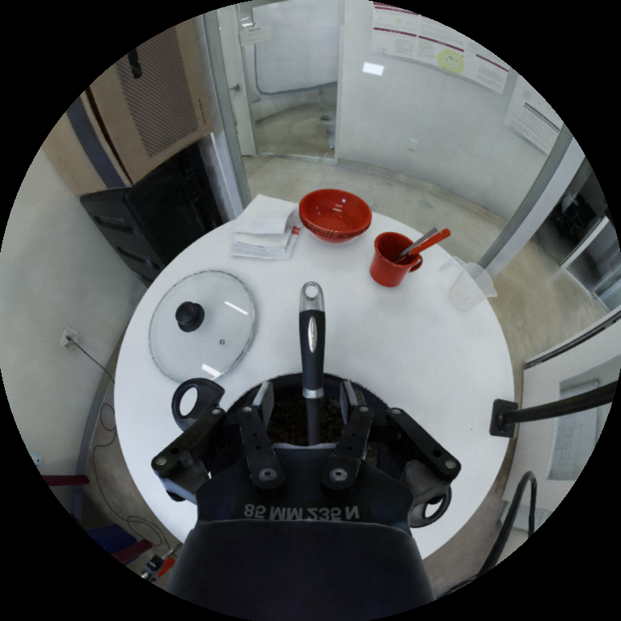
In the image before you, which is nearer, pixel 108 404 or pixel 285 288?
pixel 285 288

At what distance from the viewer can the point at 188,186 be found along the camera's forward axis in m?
0.580

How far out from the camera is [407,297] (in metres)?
0.418

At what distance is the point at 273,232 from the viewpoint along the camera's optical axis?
1.504ft

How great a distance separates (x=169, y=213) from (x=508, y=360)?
1052 millimetres

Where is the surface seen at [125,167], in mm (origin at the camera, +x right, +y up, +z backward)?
(-429, 332, -295)

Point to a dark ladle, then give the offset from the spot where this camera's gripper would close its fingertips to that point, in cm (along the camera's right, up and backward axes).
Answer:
(313,356), offset (0.6, 1.4, -6.4)

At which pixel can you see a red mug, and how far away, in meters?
(391, 276), 0.390 meters

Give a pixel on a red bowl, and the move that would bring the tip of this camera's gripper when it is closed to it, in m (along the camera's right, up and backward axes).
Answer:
(348, 211), offset (0.096, 0.307, -0.329)

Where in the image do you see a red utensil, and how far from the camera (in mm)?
[435,238], 326 mm

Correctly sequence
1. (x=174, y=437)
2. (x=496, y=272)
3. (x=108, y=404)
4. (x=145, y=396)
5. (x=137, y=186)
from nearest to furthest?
1. (x=174, y=437)
2. (x=145, y=396)
3. (x=137, y=186)
4. (x=496, y=272)
5. (x=108, y=404)

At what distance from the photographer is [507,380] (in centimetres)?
32.3

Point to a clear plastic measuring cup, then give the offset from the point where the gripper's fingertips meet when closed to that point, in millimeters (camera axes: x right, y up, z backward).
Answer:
[479, 289], offset (382, 109, -218)

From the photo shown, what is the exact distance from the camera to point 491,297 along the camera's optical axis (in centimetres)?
125.2

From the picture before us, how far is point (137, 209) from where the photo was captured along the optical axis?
44.7 cm

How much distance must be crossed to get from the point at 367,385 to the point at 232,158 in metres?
0.854

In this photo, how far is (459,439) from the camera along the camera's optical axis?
0.283 metres

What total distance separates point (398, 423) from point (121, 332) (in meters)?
1.617

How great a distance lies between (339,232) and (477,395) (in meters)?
0.431

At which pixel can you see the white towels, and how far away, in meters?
(275, 217), 0.458 meters

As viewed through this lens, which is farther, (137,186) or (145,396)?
(137,186)

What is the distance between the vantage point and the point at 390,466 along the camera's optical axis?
9.68 inches

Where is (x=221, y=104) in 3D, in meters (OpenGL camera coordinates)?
(-0.295, 0.680, -0.444)
